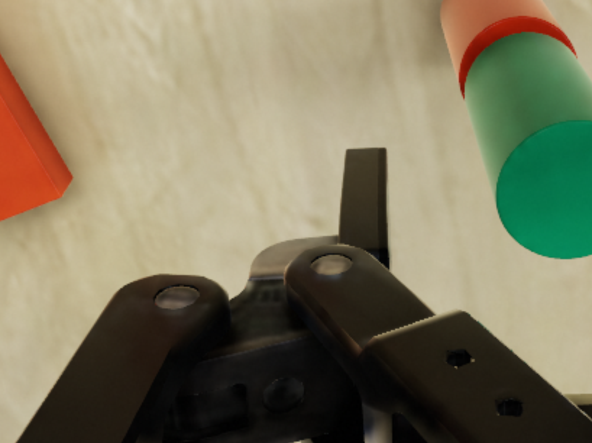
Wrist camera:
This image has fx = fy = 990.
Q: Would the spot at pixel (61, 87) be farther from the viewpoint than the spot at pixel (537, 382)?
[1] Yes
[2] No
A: 1
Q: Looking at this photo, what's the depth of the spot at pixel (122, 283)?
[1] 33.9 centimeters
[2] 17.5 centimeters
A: 1
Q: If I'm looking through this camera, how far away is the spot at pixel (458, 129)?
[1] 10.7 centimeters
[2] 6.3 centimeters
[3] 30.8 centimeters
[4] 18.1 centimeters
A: 3
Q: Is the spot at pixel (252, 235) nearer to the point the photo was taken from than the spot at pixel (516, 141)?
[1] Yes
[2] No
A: 2
